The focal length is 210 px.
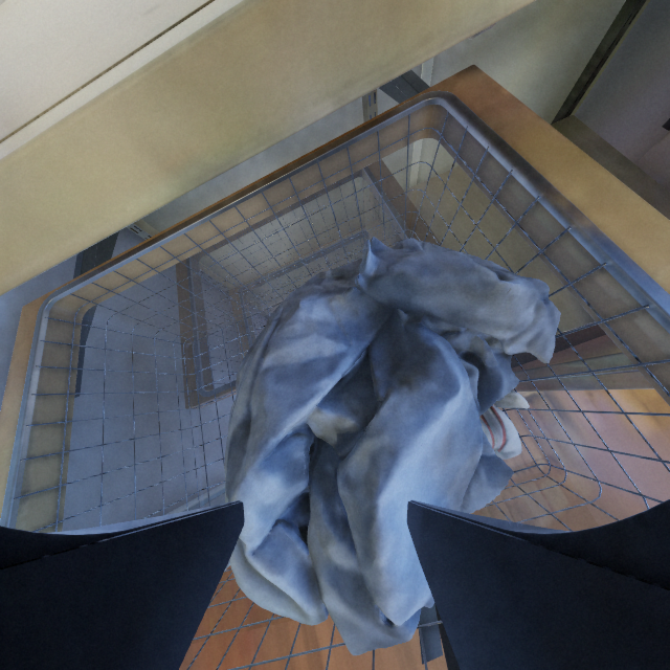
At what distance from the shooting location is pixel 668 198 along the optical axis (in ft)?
1.591

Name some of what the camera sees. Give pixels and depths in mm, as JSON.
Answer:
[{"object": "grey bed sheet", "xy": [316, 432], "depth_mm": 177}]

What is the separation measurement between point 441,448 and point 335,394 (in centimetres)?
8.9

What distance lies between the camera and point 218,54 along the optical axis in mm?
67

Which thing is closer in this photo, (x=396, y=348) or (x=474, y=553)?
(x=474, y=553)

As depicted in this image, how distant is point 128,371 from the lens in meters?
0.311

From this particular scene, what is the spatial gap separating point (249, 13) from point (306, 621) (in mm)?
293

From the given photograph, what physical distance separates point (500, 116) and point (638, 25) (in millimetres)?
839

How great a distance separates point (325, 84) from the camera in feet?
0.264

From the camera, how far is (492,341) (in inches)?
8.55

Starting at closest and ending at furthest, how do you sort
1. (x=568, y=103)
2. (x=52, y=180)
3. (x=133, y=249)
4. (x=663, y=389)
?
(x=52, y=180) → (x=663, y=389) → (x=133, y=249) → (x=568, y=103)

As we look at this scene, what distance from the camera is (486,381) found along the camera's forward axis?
229 millimetres

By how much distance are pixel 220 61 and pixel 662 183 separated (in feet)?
5.803

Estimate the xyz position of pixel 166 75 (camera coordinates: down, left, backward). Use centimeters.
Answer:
(-8.4, 5.4, -6.7)

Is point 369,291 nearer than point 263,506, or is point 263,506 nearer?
point 263,506

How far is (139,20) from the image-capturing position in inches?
3.15

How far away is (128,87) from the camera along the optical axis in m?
0.067

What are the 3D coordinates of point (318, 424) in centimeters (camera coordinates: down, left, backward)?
(7.3, 1.3, -17.0)
